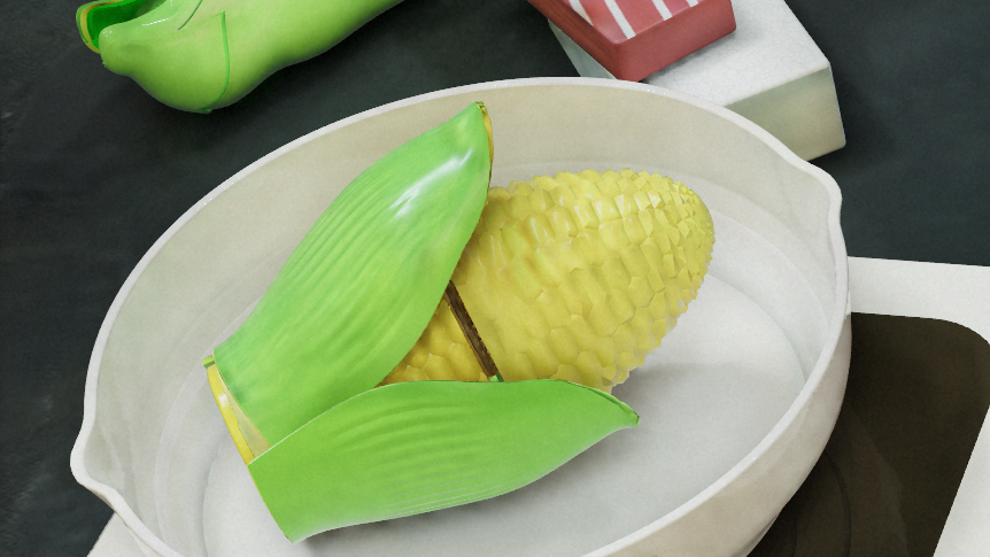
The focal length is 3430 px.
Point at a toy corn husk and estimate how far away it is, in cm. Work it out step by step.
Position in the image: (376, 223)
Endpoints: (252, 424), (491, 125)
Apparent size = √((491 − 252)² + (424 − 125)²) = 383 px
Physical size ≈ 5.7 cm
Depth = focal length × physical size ÷ apparent size = 3430 × 5.7 ÷ 383 = 51.0 cm
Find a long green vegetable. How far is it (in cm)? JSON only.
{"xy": [291, 1], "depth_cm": 67.7}
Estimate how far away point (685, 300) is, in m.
0.516
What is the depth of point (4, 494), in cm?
60.9
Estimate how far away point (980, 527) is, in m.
0.504
